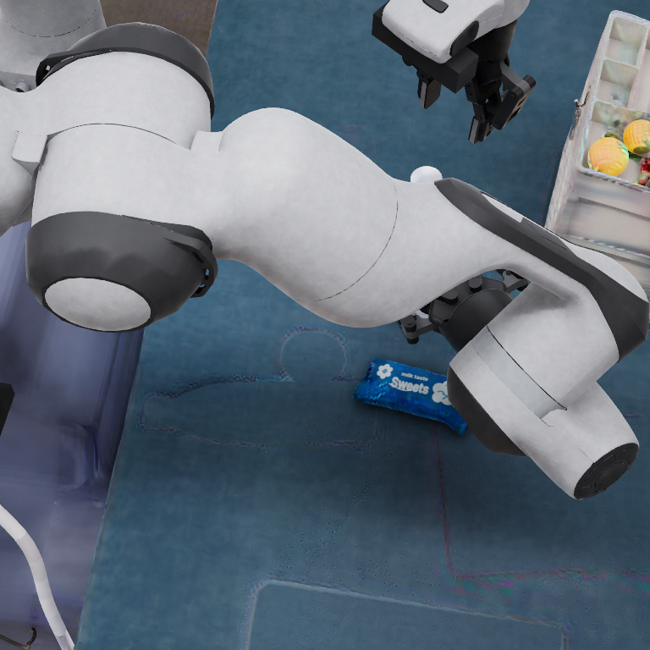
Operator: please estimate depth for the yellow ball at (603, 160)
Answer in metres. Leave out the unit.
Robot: 1.23
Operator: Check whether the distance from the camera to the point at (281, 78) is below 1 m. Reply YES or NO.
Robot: NO
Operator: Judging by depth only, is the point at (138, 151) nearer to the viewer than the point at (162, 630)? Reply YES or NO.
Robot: YES
